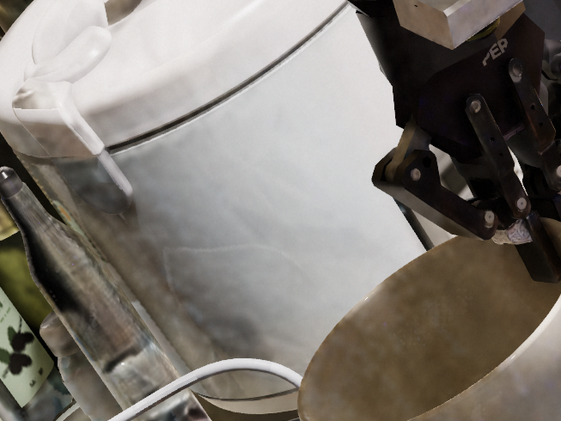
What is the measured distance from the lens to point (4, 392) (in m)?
2.019

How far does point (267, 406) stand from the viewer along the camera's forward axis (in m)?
1.852

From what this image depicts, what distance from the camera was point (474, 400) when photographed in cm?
146.1

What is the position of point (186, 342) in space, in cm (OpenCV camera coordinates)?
(-5.2, 7.4, 184.7)

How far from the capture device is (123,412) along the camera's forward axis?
5.803ft

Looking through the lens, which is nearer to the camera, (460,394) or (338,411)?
(460,394)

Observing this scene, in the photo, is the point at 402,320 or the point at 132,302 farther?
the point at 132,302

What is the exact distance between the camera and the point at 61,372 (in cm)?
189.6

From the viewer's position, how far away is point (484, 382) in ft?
4.788

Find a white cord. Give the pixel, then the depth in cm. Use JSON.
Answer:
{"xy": [155, 397], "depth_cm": 176.0}

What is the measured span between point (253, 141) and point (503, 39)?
0.257m

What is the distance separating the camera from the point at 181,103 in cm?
174.3

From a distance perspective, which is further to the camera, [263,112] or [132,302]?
[132,302]

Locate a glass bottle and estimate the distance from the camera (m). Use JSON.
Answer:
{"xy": [80, 276], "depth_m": 1.819}

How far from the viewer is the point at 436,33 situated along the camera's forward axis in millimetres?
1416

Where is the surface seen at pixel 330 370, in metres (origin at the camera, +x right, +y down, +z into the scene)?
(0.024, 0.077, 1.579)

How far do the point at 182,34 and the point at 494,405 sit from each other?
361 millimetres

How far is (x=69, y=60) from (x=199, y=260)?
13.1 centimetres

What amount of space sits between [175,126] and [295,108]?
0.211 feet
